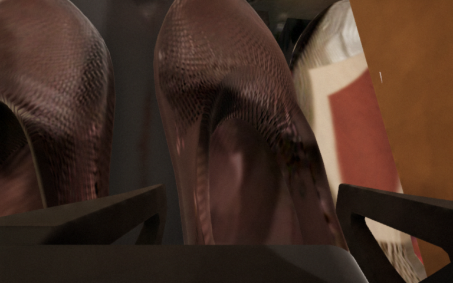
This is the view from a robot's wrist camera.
Gripper aimed at pixel (x=174, y=138), within 0.78 inches? Return a boolean.
False
Report pixel (x=379, y=160)'s offset above or below the gripper's aim line in the gripper's own frame. Report lengths in inches.
0.2 inches up
How would you describe where pixel (x=74, y=30) is, relative to the fingers, on all three gripper axes? Report lengths in inches.
4.4 inches to the left, 2.9 inches up and 3.6 inches forward
Report the distance pixel (x=379, y=160) lies ahead of the fingertips along the gripper's heading. Report lengths in inches.
1.2 inches
Exercise: find the lateral displacement from the fingertips to pixel (x=379, y=160). Report lengths in inches.
2.8 inches to the right
